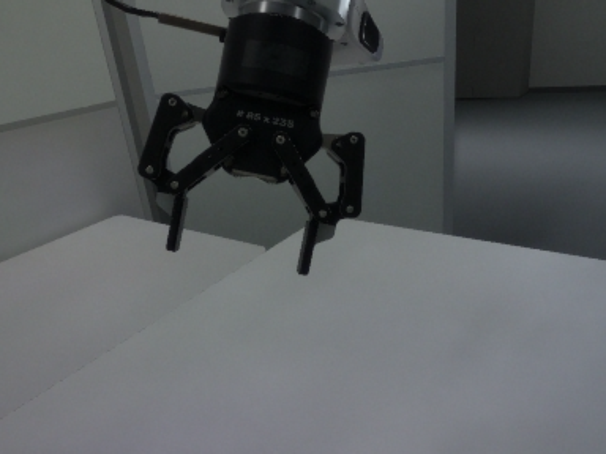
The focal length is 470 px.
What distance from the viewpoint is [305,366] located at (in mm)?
654

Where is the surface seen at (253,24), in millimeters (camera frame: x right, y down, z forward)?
(-31, -127, 292)

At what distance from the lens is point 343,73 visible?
4.731 feet

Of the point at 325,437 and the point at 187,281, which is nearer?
the point at 325,437

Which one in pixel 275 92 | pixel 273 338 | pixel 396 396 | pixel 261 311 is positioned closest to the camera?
pixel 275 92

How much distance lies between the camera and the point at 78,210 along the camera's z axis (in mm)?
1337

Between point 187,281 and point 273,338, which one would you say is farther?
point 187,281

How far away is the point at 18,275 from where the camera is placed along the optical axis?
104.5cm

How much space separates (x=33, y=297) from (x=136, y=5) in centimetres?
87.8

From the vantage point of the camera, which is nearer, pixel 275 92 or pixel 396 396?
pixel 275 92

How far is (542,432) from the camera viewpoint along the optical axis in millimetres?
518

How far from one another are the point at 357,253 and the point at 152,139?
696 mm

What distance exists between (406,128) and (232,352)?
41.81 inches

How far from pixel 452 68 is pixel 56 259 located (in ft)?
4.08

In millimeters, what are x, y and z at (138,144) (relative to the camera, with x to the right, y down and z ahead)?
(-527, -265, 1477)

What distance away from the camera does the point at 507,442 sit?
51.1 cm

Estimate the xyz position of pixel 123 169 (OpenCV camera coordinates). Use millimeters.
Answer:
(-562, -181, 1448)

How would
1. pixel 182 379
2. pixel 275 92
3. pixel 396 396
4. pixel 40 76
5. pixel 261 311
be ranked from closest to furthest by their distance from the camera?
pixel 275 92 < pixel 396 396 < pixel 182 379 < pixel 261 311 < pixel 40 76

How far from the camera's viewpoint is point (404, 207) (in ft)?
5.34

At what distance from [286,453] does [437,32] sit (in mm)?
1297

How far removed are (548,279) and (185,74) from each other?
3.686ft

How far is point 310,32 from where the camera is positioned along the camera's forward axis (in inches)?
11.67

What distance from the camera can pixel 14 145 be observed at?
1.17 metres
